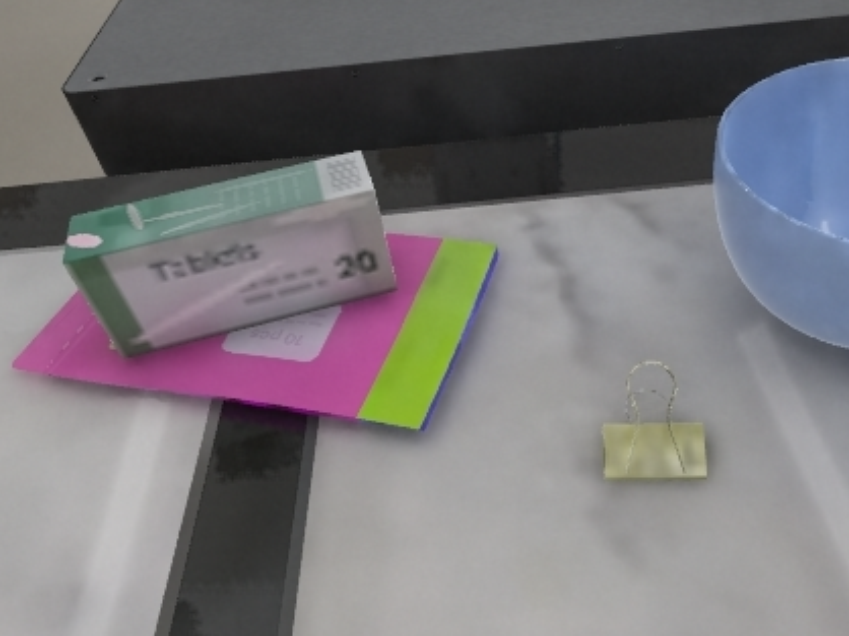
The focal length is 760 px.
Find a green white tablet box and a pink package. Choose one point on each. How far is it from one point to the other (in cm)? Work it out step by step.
Green white tablet box: pixel (159, 283), depth ≈ 33.0 cm
Pink package: pixel (413, 334), depth ≈ 34.8 cm
Gap across the image ≈ 11.0 cm
Depth gap = 34.8 − 33.0 = 1.8 cm
Total distance = √(gap across the image² + depth gap²) = √(11.0² + 1.8²) = 11.1 cm
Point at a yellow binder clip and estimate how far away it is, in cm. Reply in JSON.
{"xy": [655, 458], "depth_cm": 29.7}
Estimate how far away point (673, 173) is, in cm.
43.2
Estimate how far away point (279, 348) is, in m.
0.347
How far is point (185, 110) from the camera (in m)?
0.504
